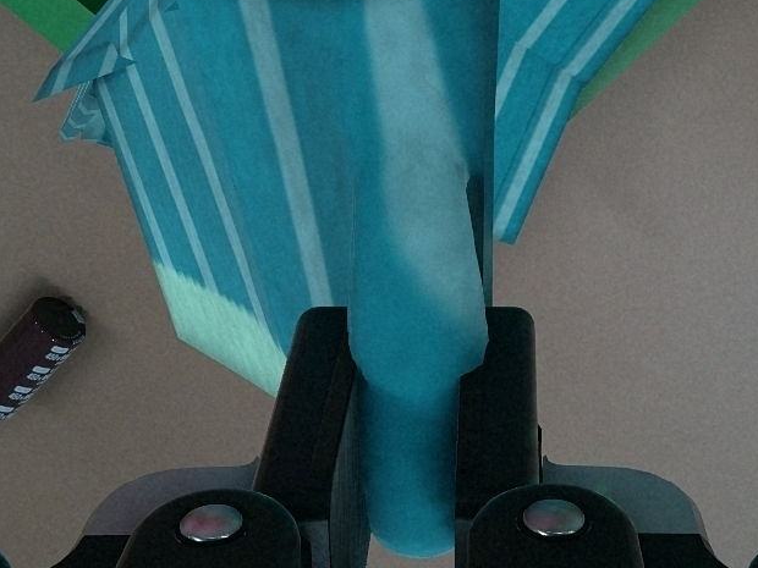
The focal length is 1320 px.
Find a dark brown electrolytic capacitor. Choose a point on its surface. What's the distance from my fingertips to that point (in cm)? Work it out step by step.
Where the fingertips would meet: pixel (419, 399), depth ≈ 13.7 cm
Dark brown electrolytic capacitor: pixel (42, 331), depth ≈ 62.4 cm
Forward = object depth - fingertip depth = 62.4 - 13.7 = 48.7 cm
Right of the fingertips ≈ -20.4 cm
Down from the fingertips ≈ 6.8 cm
Total distance = √(forward² + right² + down²) = √(48.7² + (-20.4)² + 6.8²) = 53.2 cm
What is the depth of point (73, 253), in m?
0.640
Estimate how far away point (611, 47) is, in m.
0.522
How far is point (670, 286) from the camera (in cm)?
64.8
